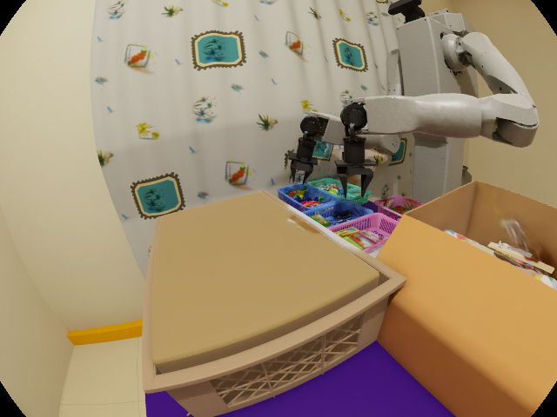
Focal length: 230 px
the depth at the blue basket at (347,206)? No need to be exact. Spell it out. Seventy-two centimetres
Tell me the distance from the camera to pixel (78,167). No need to be exact. Spell it out. Sixty-four centimetres
Camera-to-beige lattice crate at (195,400) range? No need to be exact. Spell it out. Seventeen centimetres
Assess if the pink basket at (374,224) is at a larger distance from the camera than pixel (243,405). Yes
How much distance separates the camera from pixel (47,153)? No need to be exact. Spell it out. Fifty-five centimetres
the depth at pixel (493,325)? No need to be exact. Spell it out. Thirteen centimetres
Distance of pixel (437,190) from the lens? No need to be exact. Spell it out. Seventy-seven centimetres
Quick one: depth of pixel (27,159)? No need to be exact. Spell it out. Fifty-one centimetres
